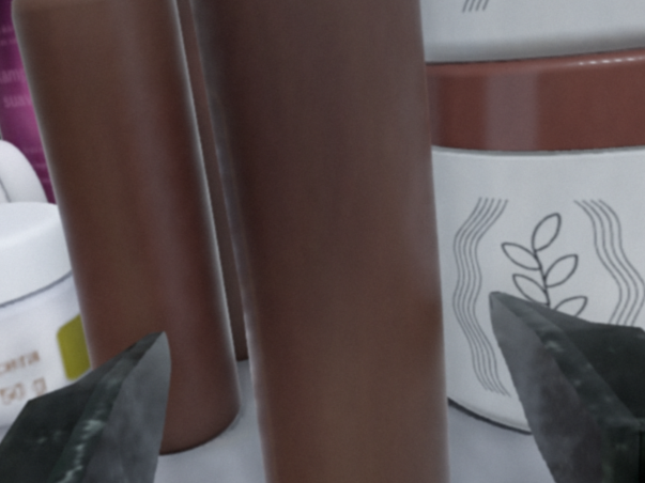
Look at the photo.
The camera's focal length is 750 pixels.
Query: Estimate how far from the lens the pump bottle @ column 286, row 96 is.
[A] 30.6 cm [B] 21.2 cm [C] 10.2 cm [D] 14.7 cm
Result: C
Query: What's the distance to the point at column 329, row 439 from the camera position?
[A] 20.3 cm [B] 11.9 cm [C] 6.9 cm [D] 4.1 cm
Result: B
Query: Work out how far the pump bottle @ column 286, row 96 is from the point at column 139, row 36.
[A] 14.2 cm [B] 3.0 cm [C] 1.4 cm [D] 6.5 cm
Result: D
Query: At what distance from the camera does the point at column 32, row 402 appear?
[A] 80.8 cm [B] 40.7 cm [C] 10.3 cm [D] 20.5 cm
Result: C
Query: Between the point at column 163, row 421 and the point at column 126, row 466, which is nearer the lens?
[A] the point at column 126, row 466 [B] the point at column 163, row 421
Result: A
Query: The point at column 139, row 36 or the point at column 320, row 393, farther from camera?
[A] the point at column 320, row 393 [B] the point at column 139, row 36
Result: B
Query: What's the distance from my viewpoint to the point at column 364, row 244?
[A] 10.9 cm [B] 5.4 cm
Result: A
